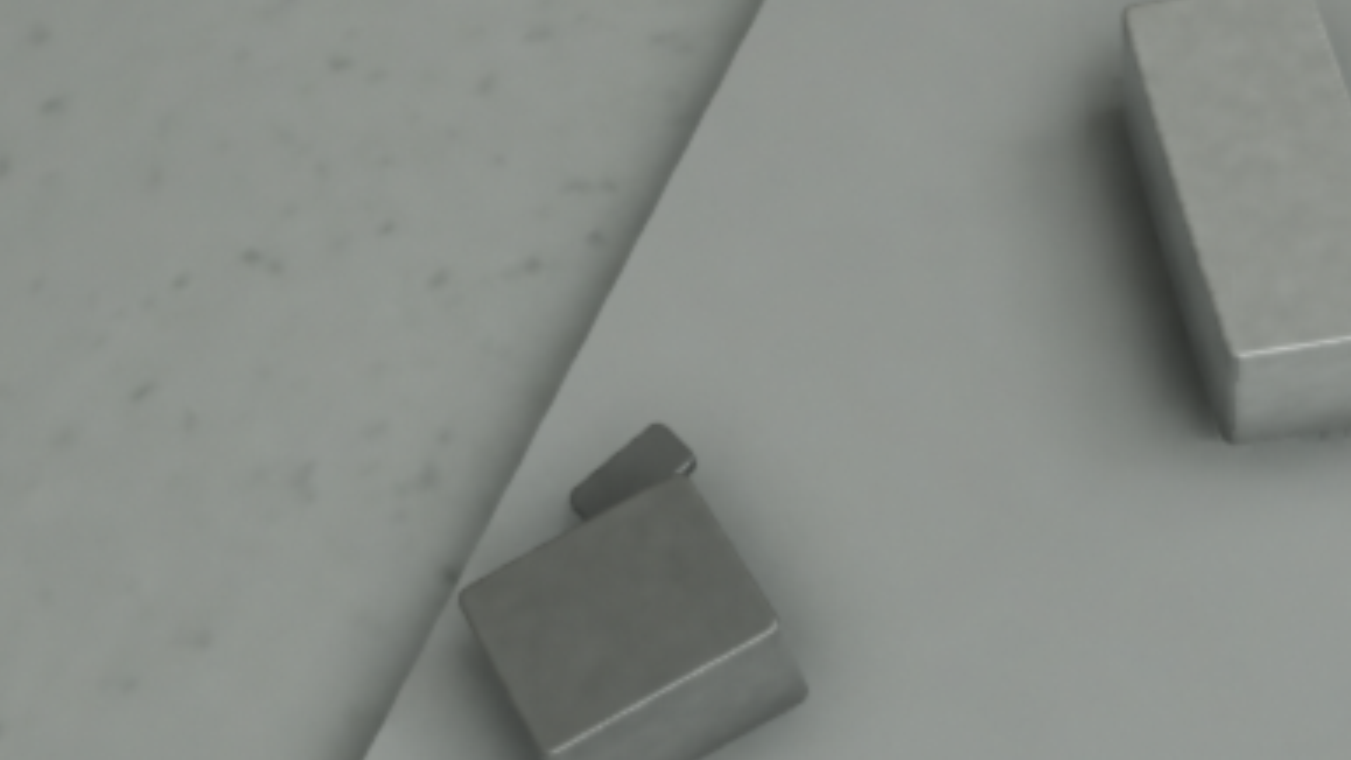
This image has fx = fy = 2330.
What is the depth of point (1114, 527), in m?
0.238
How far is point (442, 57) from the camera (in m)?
0.301
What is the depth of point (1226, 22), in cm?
24.7
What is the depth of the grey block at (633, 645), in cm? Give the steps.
Actual size ≈ 2.6 cm
Opposite edges: (514, 710), (755, 579)
Size in the image = √((755 - 514)² + (710 - 579)²) = 274 px
Depth = focal length · actual size / size in the image = 2330 · 2.6 / 274 = 22.1 cm
